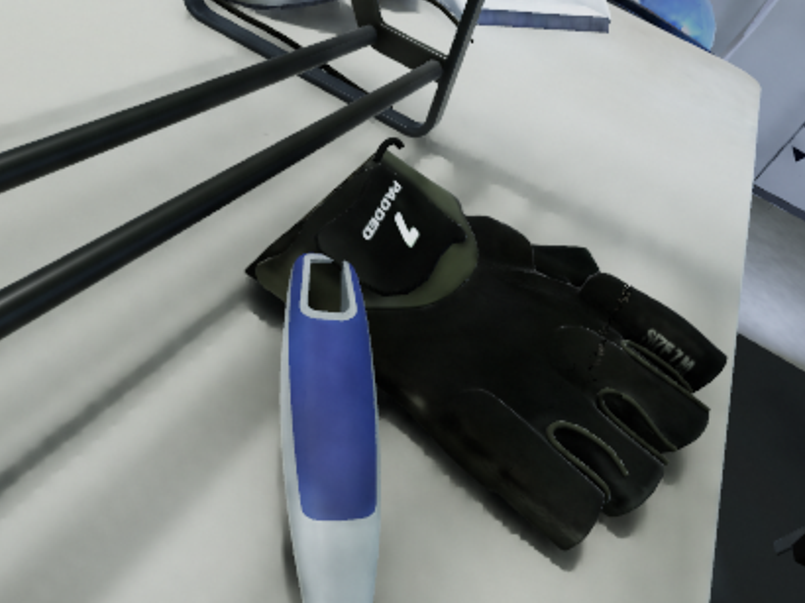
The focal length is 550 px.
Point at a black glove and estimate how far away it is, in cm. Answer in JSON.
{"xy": [576, 387], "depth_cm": 18.9}
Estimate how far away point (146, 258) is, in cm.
20.2
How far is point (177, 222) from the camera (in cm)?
15.5
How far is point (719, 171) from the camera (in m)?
0.430
